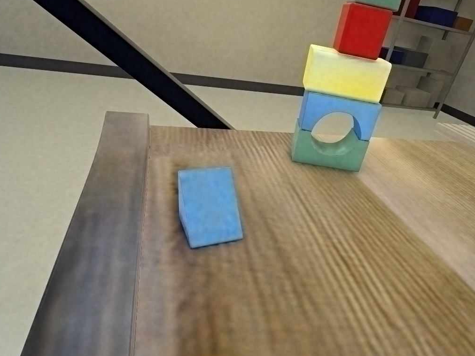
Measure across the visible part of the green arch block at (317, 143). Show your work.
Actual span ≈ 6.5 cm
Opposite edges: (292, 139), (365, 152)
Span in pixels = sqrt((365 - 292)^2 + (152 - 139)^2) = 74 px
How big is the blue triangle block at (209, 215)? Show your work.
Actual span ≈ 4.1 cm
Opposite edges: (201, 169), (214, 244)
Span in pixels = sqrt((214 - 201)^2 + (244 - 169)^2) = 76 px
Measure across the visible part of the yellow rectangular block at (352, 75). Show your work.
Actual span ≈ 6.2 cm
Opposite edges: (305, 66), (386, 82)
Span in pixels = sqrt((386 - 305)^2 + (82 - 66)^2) = 83 px
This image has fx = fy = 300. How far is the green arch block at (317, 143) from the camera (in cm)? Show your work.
Distance = focal length * actual span / span in pixels = 300 * 6.5 / 74 = 26.4 cm
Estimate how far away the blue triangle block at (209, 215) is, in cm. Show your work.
Distance = focal length * actual span / span in pixels = 300 * 4.1 / 76 = 16.2 cm
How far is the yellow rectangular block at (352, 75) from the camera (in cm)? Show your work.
Distance = focal length * actual span / span in pixels = 300 * 6.2 / 83 = 22.4 cm
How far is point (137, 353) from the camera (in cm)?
10.7
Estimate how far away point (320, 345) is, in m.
0.121
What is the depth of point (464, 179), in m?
0.298
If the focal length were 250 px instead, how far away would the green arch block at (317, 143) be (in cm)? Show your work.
Distance = focal length * actual span / span in pixels = 250 * 6.5 / 74 = 22.0 cm
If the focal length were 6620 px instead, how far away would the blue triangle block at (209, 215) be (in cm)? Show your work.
Distance = focal length * actual span / span in pixels = 6620 * 4.1 / 76 = 357.1 cm
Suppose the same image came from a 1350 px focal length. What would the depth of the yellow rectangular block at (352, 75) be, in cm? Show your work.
Distance = focal length * actual span / span in pixels = 1350 * 6.2 / 83 = 100.8 cm
